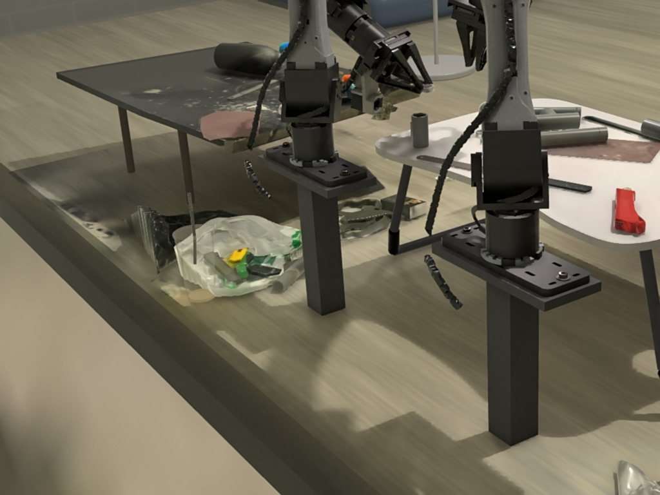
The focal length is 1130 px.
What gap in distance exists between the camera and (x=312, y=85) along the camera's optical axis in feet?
5.405

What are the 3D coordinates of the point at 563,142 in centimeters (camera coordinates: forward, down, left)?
(170.8, -15.8, -35.4)

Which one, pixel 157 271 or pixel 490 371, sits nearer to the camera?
pixel 490 371

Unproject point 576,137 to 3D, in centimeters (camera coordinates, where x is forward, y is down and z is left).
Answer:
(170.4, -16.6, -37.2)

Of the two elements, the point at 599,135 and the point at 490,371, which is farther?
the point at 599,135

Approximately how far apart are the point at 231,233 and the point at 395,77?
0.435m

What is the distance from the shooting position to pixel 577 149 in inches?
66.81

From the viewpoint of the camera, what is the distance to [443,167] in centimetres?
132.6

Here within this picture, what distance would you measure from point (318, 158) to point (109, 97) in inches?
29.44

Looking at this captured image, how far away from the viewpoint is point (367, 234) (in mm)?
2057

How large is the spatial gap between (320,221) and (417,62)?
31.0cm

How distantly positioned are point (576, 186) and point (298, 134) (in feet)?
1.345

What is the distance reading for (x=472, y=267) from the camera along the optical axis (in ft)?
4.401

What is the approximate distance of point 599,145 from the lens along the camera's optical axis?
1703 millimetres

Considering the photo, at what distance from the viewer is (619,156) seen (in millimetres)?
1652

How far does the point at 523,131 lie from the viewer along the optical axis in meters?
1.287

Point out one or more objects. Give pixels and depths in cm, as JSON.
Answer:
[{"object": "red utility knife", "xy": [633, 223], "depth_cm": 139.0}]

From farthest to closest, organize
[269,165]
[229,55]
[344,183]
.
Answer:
[229,55]
[269,165]
[344,183]
